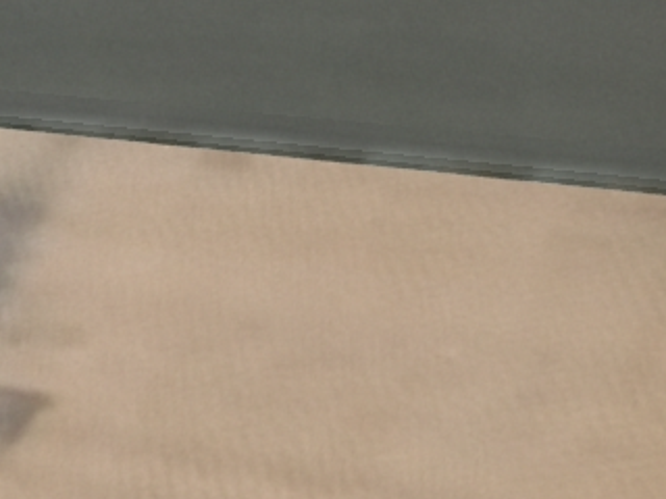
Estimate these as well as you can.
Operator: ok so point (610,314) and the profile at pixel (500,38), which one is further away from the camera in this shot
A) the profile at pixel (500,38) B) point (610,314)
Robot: B)
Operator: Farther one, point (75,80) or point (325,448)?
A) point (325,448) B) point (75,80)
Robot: A)
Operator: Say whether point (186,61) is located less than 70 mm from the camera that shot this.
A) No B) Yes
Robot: A)
